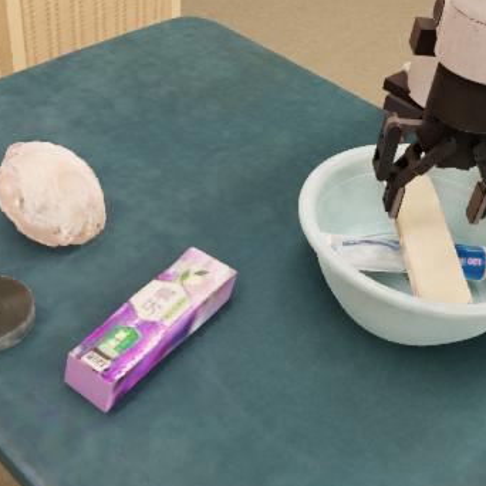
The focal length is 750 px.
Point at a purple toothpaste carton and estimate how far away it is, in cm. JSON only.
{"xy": [192, 284], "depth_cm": 72.3}
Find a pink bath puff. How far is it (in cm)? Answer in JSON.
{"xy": [43, 178], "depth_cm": 75.9}
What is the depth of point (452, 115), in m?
0.630
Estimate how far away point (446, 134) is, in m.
0.663
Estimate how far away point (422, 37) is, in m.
0.670
